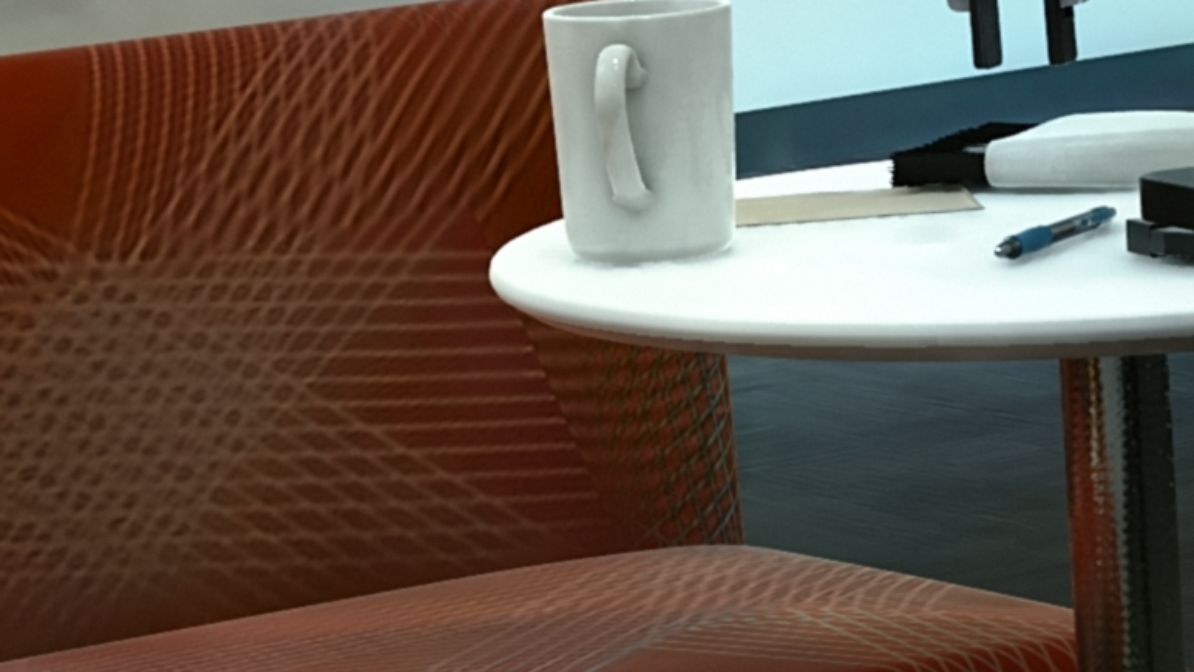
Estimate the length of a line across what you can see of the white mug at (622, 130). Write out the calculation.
Actual span: about 8.7 cm
Edge pixels: (554, 132), (733, 127)
Span in the image = sqrt((733 - 554)^2 + (132 - 127)^2) = 179 px
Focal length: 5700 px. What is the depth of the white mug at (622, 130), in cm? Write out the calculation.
Depth = focal length * actual span / span in the image = 5700 * 8.7 / 179 = 277.0 cm
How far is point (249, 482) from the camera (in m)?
3.460
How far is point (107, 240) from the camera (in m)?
3.398
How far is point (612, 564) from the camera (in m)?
3.520
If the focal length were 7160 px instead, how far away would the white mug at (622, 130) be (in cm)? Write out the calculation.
Depth = focal length * actual span / span in the image = 7160 * 8.7 / 179 = 348.0 cm
